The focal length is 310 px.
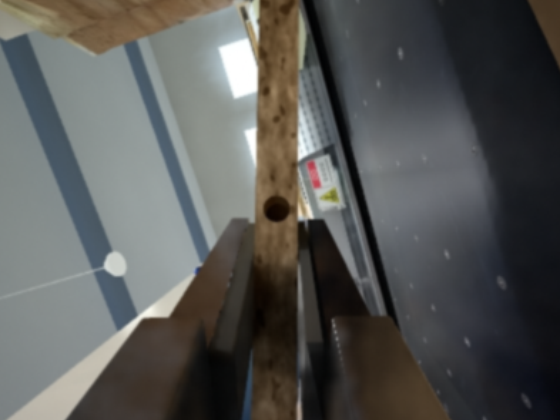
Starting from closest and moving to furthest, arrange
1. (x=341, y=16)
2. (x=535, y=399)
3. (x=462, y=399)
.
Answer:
1. (x=535, y=399)
2. (x=462, y=399)
3. (x=341, y=16)

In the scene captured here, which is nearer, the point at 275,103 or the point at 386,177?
the point at 275,103

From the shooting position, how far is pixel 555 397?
15.2 centimetres

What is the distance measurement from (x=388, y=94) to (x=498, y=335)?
0.732 feet

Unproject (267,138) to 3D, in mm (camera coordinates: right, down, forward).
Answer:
(-2, -14, 63)

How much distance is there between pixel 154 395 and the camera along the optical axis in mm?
25

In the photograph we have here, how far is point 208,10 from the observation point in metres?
0.56

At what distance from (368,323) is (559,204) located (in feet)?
0.45

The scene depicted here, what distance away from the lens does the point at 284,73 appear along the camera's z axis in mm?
65

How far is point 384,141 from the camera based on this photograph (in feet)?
1.16

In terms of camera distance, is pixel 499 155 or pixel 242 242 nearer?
pixel 242 242

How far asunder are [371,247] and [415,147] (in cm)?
35.7

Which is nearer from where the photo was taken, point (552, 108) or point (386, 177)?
point (552, 108)

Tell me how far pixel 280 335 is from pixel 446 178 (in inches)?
8.10

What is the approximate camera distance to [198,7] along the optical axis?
0.55 meters

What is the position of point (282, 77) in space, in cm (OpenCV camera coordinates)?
(0.1, -2.7, 6.5)

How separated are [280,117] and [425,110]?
20.0 cm

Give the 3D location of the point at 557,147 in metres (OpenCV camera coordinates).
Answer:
(0.107, -0.024, 0.114)

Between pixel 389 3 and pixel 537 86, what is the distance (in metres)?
0.16

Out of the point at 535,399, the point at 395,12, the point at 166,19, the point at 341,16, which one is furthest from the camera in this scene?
the point at 166,19

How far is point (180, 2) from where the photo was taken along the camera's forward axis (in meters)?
0.52

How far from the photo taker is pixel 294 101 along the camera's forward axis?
0.210 feet

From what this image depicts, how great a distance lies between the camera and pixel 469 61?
158 mm
